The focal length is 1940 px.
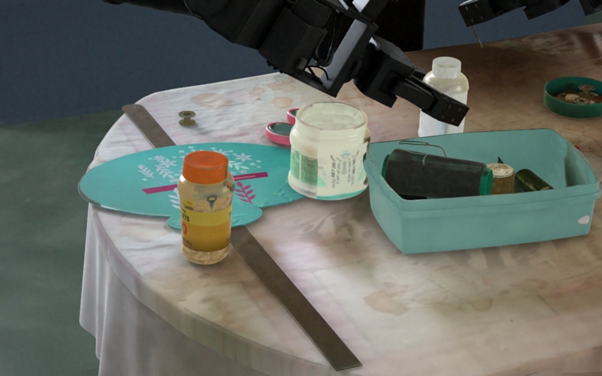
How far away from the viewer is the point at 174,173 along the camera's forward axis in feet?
7.164

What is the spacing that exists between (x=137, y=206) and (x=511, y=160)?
1.390 feet

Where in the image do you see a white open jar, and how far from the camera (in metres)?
(332, 174), 2.125 metres

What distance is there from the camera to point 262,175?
2186 millimetres

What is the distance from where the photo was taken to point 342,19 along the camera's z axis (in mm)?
2619

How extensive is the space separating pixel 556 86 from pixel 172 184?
1.783 feet

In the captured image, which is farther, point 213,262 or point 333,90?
point 333,90

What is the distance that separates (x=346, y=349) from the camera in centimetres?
185.0

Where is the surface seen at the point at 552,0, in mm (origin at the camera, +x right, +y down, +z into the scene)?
(276, -206, 2127)

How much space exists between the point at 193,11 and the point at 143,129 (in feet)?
0.605

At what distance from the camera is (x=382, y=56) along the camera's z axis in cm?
219.4

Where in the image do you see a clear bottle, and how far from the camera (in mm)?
(203,206), 1962 mm

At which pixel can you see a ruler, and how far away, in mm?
[286, 297], 1939 mm

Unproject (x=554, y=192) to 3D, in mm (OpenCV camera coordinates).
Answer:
(266, 5, 2033)

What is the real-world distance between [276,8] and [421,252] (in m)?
0.344

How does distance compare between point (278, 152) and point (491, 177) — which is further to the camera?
point (278, 152)

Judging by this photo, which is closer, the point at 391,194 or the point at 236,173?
the point at 391,194

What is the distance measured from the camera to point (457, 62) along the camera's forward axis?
89.14 inches

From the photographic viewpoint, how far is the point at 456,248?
6.691ft

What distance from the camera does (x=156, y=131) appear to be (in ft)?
7.507
